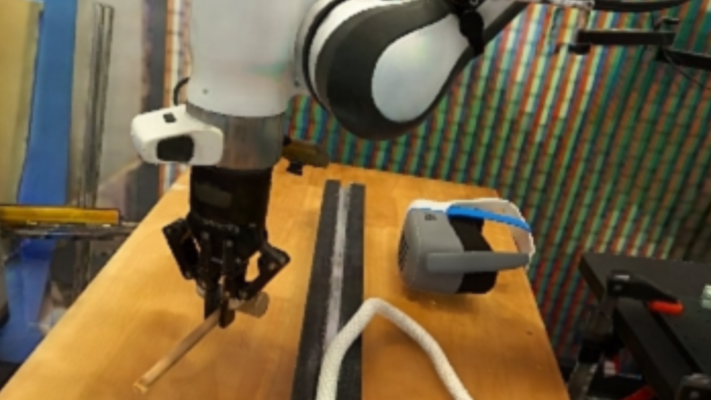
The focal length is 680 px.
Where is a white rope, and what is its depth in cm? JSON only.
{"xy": [325, 392], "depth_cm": 62.8}
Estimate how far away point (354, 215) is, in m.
1.027
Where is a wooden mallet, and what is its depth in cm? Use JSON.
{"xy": [197, 333], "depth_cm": 66.6}
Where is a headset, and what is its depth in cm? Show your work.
Pixel: (442, 229)
Endpoints: (398, 249), (533, 244)
Apparent span = √((533 - 398)² + (249 - 244)²) = 135 px
Physical span ≈ 18.4 cm
Depth = focal length × physical span / apparent span = 680 × 18.4 / 135 = 92.7 cm
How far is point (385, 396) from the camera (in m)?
0.745
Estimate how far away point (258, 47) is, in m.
0.533
